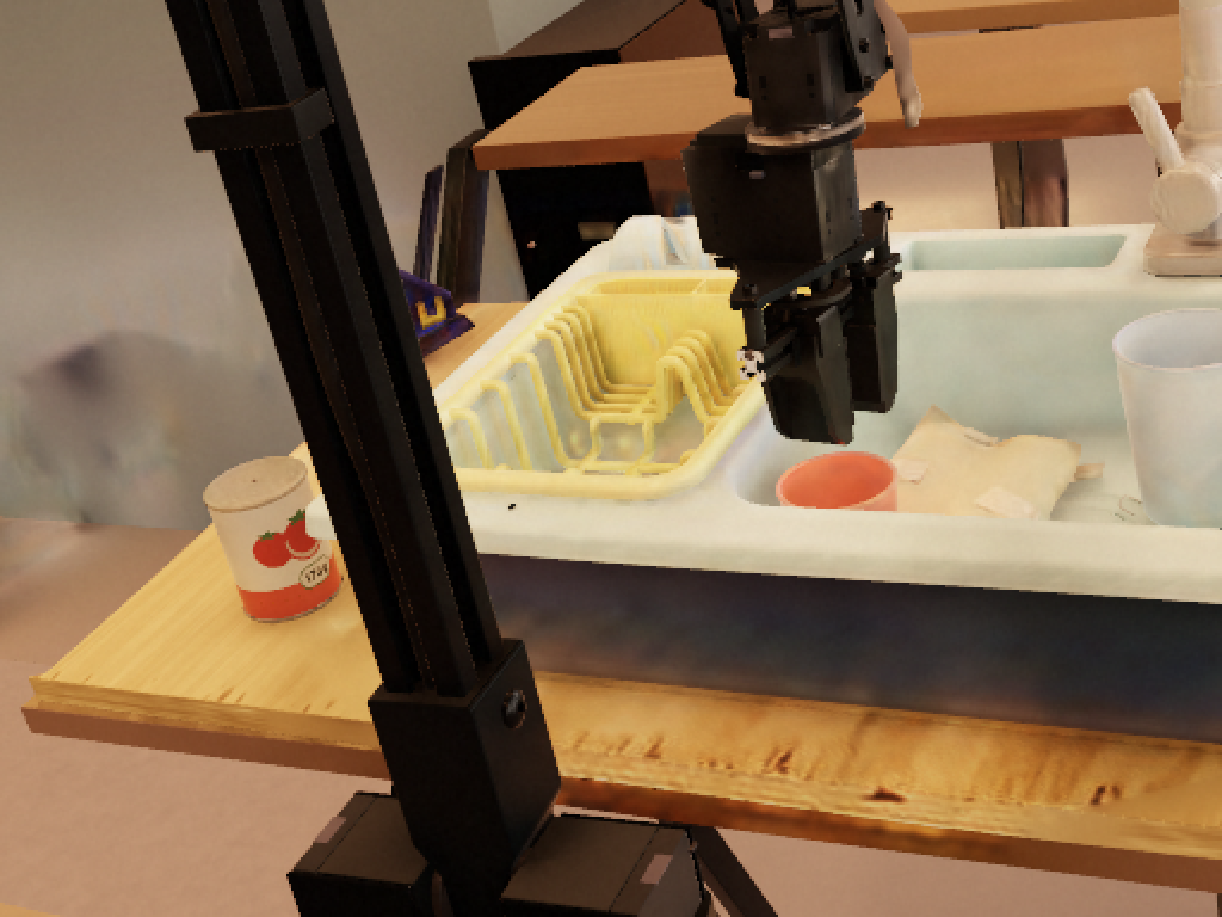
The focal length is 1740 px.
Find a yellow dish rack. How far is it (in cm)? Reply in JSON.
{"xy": [690, 337], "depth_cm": 73.7}
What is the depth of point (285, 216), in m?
0.32
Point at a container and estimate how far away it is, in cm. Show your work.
Pixel: (292, 588)
Edge pixels: (247, 463), (302, 616)
Apparent span = √((302 − 247)² + (616 − 463)²) = 163 px
True span ≈ 7.1 cm
Depth = focal length × true span ÷ apparent span = 1740 × 7.1 ÷ 163 = 75.8 cm
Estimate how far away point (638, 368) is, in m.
0.77
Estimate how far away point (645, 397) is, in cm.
75.9
